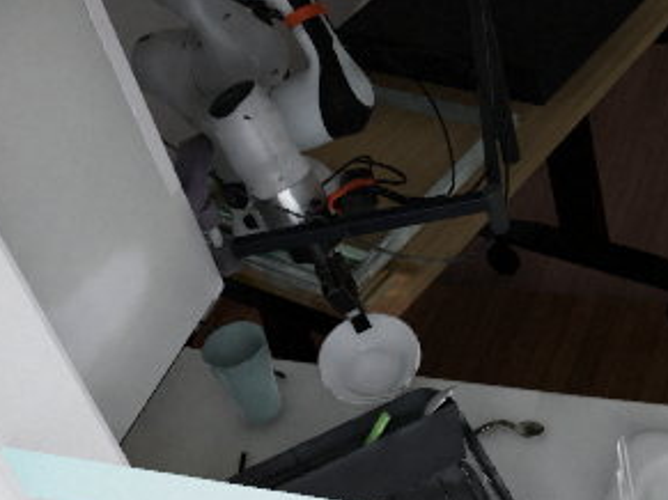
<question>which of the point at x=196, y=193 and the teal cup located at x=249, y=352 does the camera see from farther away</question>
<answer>the teal cup located at x=249, y=352</answer>
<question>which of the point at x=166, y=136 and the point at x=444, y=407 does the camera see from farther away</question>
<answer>the point at x=166, y=136</answer>
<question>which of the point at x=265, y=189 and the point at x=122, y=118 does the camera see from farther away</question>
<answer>the point at x=265, y=189</answer>
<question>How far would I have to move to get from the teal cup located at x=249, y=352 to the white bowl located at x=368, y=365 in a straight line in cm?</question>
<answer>18 centimetres</answer>
